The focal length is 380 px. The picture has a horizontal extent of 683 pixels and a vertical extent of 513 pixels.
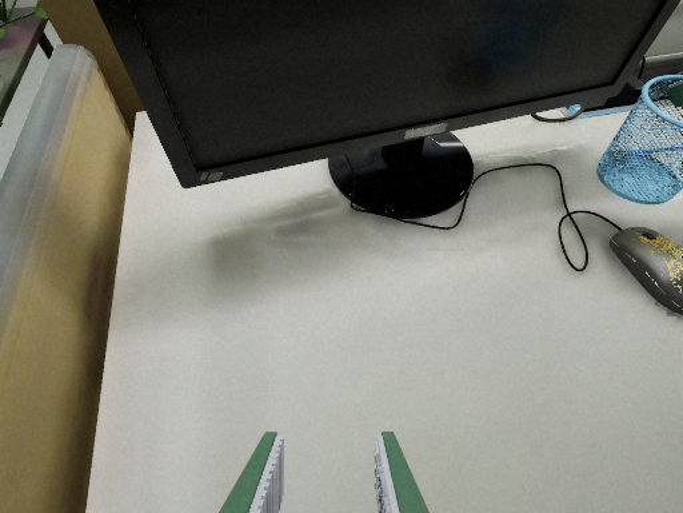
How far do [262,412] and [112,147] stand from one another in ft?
1.61

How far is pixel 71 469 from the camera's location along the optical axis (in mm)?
363

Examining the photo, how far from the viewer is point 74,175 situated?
459 mm

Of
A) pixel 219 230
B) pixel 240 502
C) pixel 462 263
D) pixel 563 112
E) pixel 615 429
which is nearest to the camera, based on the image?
pixel 240 502

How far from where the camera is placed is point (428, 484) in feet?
1.05

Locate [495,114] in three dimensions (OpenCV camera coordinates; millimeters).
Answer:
(187, -172, 460)

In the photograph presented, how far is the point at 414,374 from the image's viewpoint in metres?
0.37

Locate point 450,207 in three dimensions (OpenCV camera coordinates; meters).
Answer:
(0.141, -0.063, 0.492)

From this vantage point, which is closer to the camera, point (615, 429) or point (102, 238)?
point (615, 429)

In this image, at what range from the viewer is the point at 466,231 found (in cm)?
47.8

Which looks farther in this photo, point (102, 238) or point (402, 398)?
point (102, 238)

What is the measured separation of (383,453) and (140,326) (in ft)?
1.16

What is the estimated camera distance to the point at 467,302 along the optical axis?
420 mm

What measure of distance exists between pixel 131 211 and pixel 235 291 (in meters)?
0.20

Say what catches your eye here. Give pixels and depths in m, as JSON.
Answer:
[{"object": "blue mesh container", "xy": [616, 186], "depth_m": 0.414}, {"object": "dark grey computer mouse", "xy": [632, 254], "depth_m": 0.431}]

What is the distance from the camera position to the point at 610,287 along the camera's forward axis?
431mm

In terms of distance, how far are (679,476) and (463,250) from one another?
10.87 inches

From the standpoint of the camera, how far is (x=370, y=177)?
51.1cm
